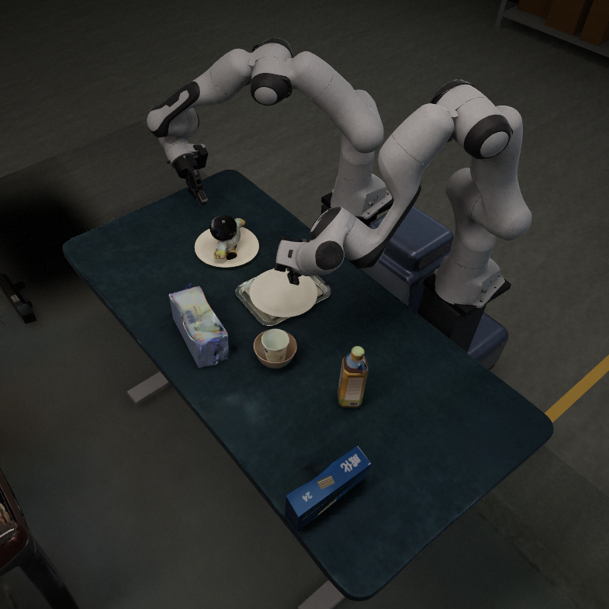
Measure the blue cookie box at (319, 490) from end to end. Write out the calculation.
Real size ≈ 23.0 cm
Endpoints: (287, 517), (365, 455)
Size in the image = √((365 − 287)² + (517 − 455)²) = 100 px
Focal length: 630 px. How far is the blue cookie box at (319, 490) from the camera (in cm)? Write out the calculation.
Distance from the camera = focal length × real size ÷ size in the image = 630 × 23.0 ÷ 100 = 144.9 cm
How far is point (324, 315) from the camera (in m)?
1.894
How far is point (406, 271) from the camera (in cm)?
207.6
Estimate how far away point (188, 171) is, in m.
2.119
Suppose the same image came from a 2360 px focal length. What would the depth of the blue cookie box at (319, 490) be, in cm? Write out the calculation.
Distance from the camera = focal length × real size ÷ size in the image = 2360 × 23.0 ÷ 100 = 542.8 cm
